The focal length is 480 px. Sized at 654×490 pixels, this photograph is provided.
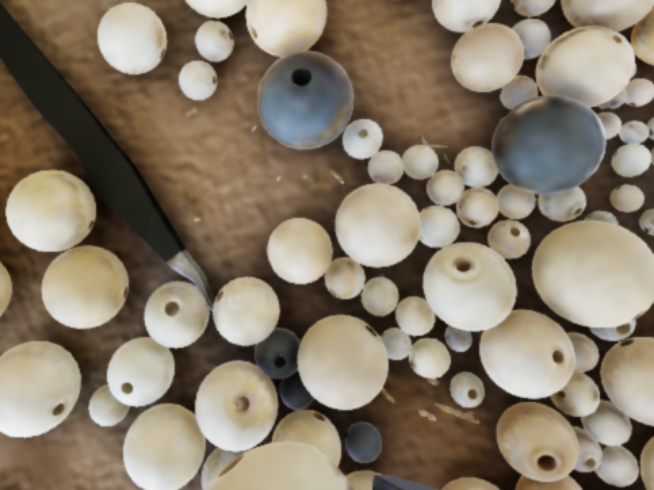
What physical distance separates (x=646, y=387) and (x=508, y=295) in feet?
0.146

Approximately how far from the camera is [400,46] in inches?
6.00

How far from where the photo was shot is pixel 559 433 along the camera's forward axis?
0.147 m

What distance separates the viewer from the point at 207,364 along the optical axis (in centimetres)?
15.5

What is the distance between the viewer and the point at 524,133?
0.442 ft

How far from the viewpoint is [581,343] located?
0.155 m

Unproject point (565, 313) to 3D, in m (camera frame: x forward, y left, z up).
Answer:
(0.144, -0.064, -0.017)

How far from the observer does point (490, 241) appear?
0.153 m

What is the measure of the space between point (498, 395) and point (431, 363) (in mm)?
31

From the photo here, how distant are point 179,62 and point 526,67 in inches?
4.39

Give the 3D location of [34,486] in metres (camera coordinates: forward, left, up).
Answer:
(0.154, 0.096, -0.077)

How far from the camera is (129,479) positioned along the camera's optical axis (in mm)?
156

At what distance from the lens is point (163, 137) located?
0.485 ft

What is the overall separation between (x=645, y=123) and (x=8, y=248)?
0.208 metres
